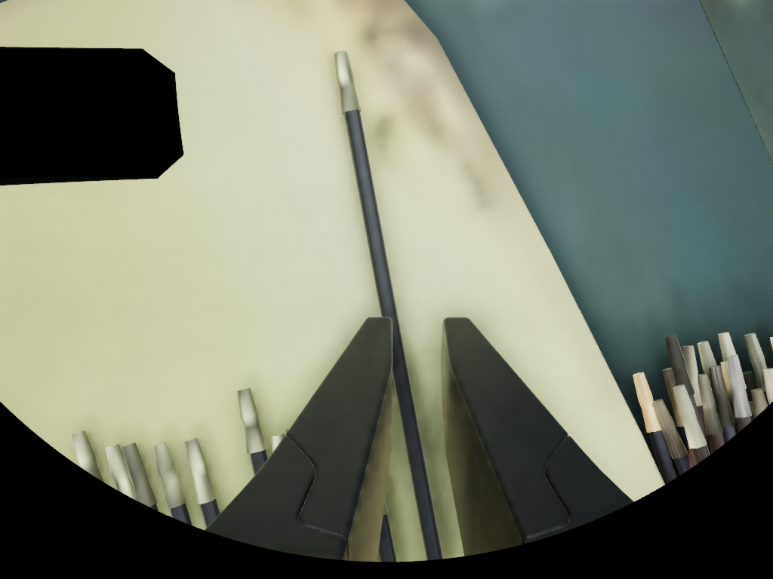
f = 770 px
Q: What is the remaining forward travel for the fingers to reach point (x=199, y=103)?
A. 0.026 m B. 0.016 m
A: A.
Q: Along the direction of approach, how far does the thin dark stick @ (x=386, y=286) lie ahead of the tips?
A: 0.007 m.
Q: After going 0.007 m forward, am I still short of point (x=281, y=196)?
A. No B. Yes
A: B.
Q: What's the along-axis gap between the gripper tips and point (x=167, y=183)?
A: 0.017 m.
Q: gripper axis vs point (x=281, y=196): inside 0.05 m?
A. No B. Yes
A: B.
